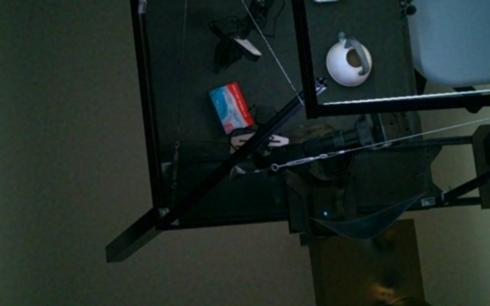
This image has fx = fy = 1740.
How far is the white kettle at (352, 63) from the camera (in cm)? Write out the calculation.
Actual span ≈ 13.0 cm
Edges: (328, 51), (369, 72)
Span in the image = √((369 − 328)² + (72 − 51)²) = 46 px
Depth = focal length × actual span ÷ span in the image = 1740 × 13.0 ÷ 46 = 491.7 cm
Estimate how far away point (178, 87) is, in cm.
455.5
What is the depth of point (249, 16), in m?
4.442
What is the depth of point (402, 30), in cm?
476.1
